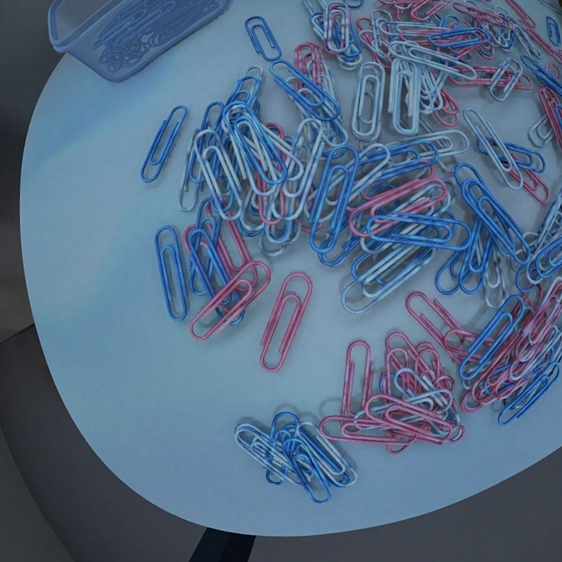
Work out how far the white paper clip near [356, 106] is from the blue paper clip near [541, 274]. 7.6 cm
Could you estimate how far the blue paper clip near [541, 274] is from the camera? 6.2 cm
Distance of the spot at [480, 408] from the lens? 7.2 cm
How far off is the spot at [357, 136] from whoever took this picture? 7.6 cm
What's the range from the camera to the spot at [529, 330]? 6.3 cm
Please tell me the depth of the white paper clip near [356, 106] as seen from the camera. 7.3 cm
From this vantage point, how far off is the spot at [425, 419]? 7.3 cm
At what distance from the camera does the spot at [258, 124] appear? 7.1 cm
